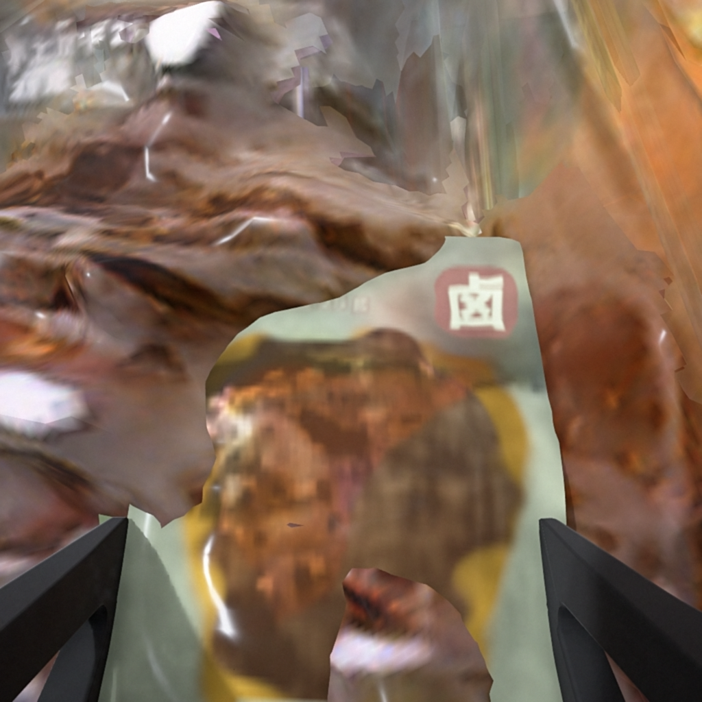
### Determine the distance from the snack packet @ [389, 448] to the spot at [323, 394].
around 15 mm

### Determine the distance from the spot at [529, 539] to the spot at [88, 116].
around 124 mm

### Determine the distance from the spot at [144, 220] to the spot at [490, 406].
around 74 mm

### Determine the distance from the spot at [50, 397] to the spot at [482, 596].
around 74 mm

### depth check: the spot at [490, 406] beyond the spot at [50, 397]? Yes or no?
yes

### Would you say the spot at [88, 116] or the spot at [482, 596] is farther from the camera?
the spot at [88, 116]

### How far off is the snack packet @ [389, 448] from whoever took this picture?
around 115 mm

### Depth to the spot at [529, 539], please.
around 113 mm

